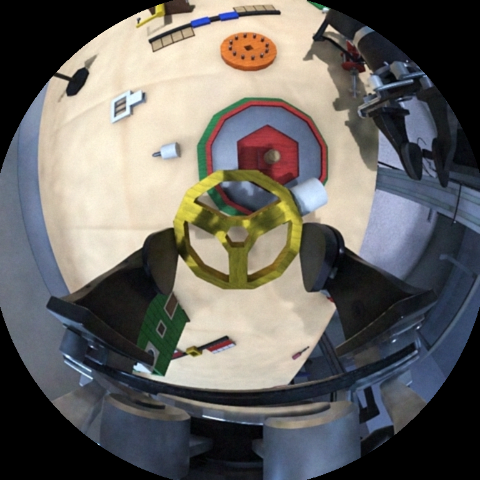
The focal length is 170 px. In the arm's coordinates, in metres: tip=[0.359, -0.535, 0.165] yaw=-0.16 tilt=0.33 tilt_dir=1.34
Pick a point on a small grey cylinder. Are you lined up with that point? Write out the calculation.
Small grey cylinder: at (169, 152)
Where the gripper would land: (238, 206)
Offset right in the image ~ -0.081 m
Offset up in the image ~ 0.073 m
Image right, in the arm's axes = (cos(yaw), sin(yaw)) = (cos(-0.16), sin(-0.16)) = (0.987, -0.159)
Image up, in the arm's axes = (-sin(yaw), cos(yaw)) = (0.159, 0.987)
Move = offset right * image right + offset up * image up = -0.081 * (0.987, -0.159) + 0.073 * (0.159, 0.987) = (-0.068, 0.085) m
Target = tip + move = (0.359, -0.535) + (-0.068, 0.085) = (0.291, -0.450) m
Length of the move = sqrt((-0.068)**2 + 0.085**2) = 0.109 m
Lined up (within 0.02 m)? 0.109 >= 0.02, so no
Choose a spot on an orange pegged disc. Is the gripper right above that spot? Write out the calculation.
Orange pegged disc: at (234, 55)
Where the gripper would land: (238, 206)
Offset right in the image ~ 0.005 m, after correcting for the viewing angle (in raw pixels, the point is left of the landing spot)
Offset up in the image ~ 0.210 m
Image right, in the arm's axes = (cos(yaw), sin(yaw)) = (cos(-0.16), sin(-0.16)) = (0.987, -0.159)
Image up, in the arm's axes = (-sin(yaw), cos(yaw)) = (0.159, 0.987)
Move = offset right * image right + offset up * image up = 0.005 * (0.987, -0.159) + 0.210 * (0.159, 0.987) = (0.038, 0.206) m
Target = tip + move = (0.359, -0.535) + (0.038, 0.206) = (0.397, -0.329) m
Length of the move = sqrt(0.038**2 + 0.206**2) = 0.209 m
Lined up (within 0.02 m)? 0.209 >= 0.02, so no
